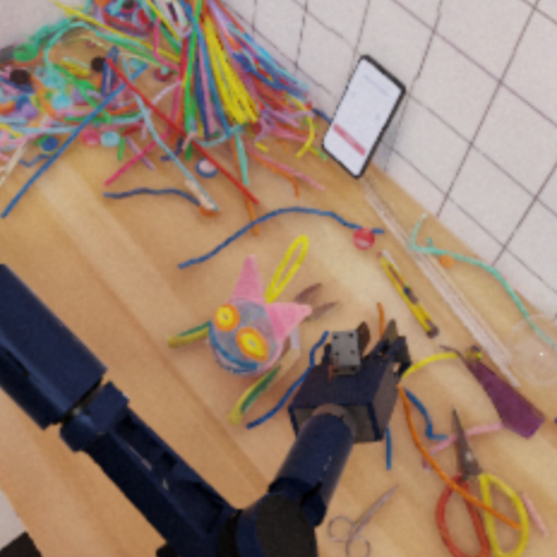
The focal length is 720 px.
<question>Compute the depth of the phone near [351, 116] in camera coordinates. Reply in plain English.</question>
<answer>About 95.2 cm.</answer>
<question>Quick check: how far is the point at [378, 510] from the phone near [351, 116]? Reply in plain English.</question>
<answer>49.2 cm or so.</answer>
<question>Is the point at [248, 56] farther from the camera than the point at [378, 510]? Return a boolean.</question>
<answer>true</answer>
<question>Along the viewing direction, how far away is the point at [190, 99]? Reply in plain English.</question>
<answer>103.1 cm or so.</answer>
